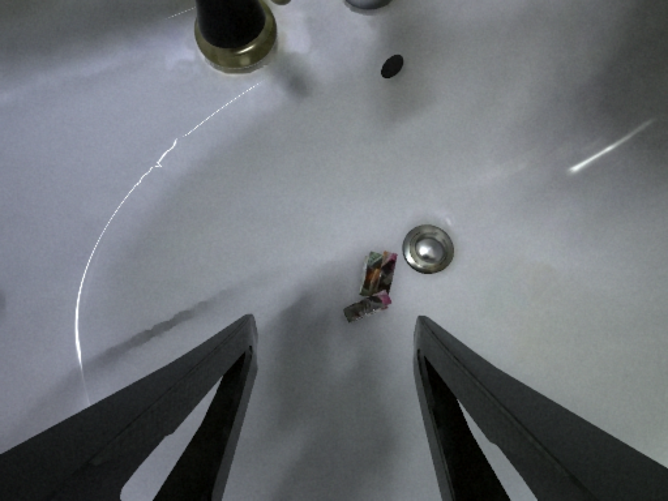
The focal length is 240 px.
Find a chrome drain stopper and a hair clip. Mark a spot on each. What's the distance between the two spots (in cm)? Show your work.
Chrome drain stopper: at (436, 247), depth ≈ 28.3 cm
Hair clip: at (389, 262), depth ≈ 27.5 cm
Gap across the image ≈ 6.1 cm
Depth gap = 28.3 - 27.5 = 0.8 cm
Total distance = √(gap across the image² + depth gap²) = √(6.1² + 0.8²) = 6.2 cm
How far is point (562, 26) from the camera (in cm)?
22.2
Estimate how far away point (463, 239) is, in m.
0.30
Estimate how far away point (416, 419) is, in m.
0.19
